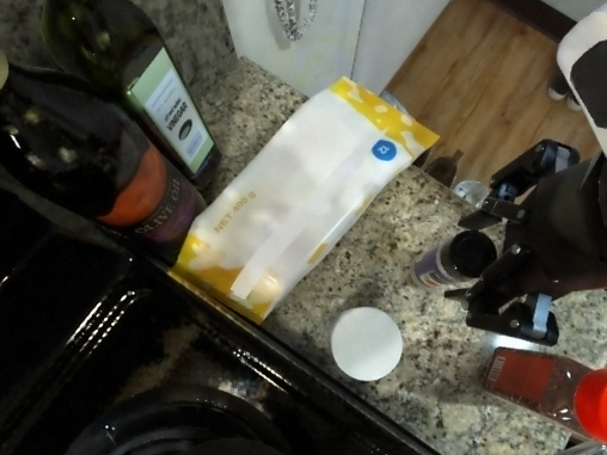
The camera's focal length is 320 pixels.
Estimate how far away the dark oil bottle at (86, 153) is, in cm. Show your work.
Real size ≈ 8.0 cm
Edge pixels: (55, 203), (118, 103)
Apparent size = √((118 − 55)² + (203 − 103)²) = 118 px
Depth = focal length × real size ÷ apparent size = 320 × 8.0 ÷ 118 = 21.7 cm
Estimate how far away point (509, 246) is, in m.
0.23
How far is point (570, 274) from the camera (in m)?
0.17
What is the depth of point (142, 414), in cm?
30.1
